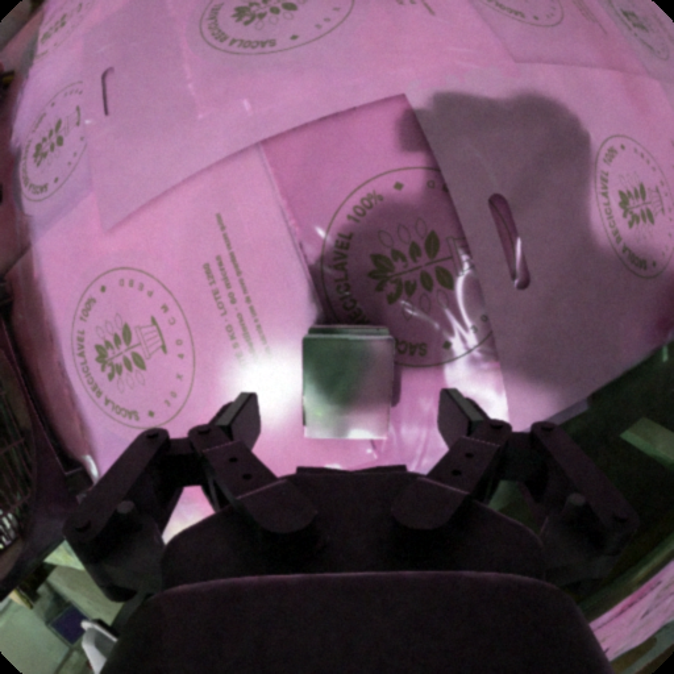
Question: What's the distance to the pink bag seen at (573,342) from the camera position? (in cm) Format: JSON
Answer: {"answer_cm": 22.8}

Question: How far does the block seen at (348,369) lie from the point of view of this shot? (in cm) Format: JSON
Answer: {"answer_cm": 20.4}

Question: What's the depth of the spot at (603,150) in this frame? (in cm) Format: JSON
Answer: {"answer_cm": 19.2}

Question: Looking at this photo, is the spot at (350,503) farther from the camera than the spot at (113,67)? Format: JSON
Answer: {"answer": false}

